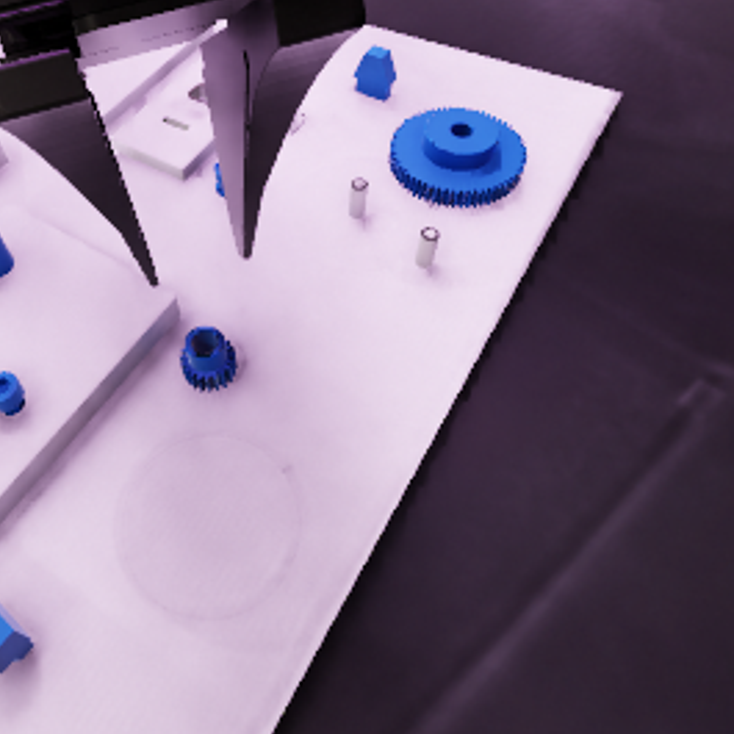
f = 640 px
the large blue round gear seen at [450, 173] z distance from camera (centimetres): 30.4
camera-to-point [439, 566] distance (centimetres): 23.6
farther from camera (point [527, 439] vs point [81, 635]): point [527, 439]
Euclidean the large blue round gear seen at [450, 173]–point [120, 724] (centimetres): 25.1
camera-to-point [499, 710] distance (centimetres): 21.6
spatial distance point [527, 439] to point [439, 566] (centimetres): 5.9
distance camera to point [128, 666] (centimetres): 20.0
